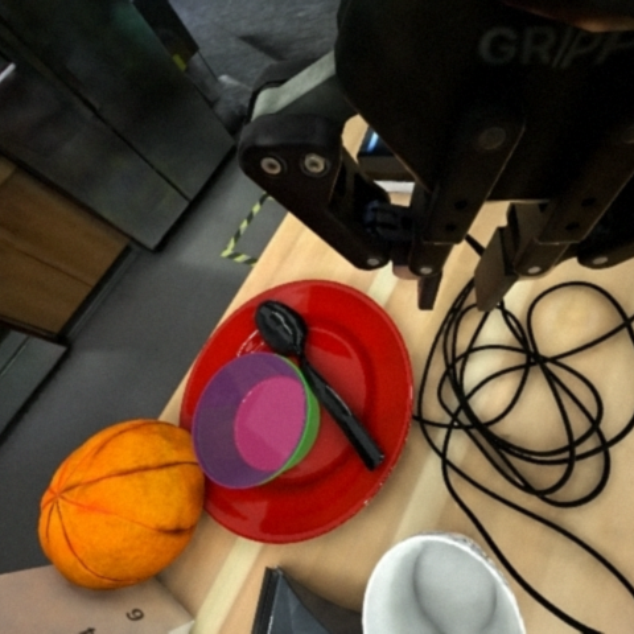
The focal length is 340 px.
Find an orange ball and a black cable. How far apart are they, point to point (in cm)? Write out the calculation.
Orange ball: pixel (124, 499), depth ≈ 27.3 cm
Black cable: pixel (485, 431), depth ≈ 28.0 cm
Gap in the image plane ≈ 29.3 cm
Depth gap = 28.0 - 27.3 = 0.7 cm
Straight-line distance = √(gap in the image plane² + depth gap²) = √(29.3² + 0.7²) = 29.3 cm
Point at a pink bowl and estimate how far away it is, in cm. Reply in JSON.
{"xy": [246, 432], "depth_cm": 35.5}
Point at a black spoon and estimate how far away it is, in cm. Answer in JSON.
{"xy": [270, 320], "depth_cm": 38.5}
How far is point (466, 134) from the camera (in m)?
0.06
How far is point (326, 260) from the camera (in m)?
0.43
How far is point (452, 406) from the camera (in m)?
0.31
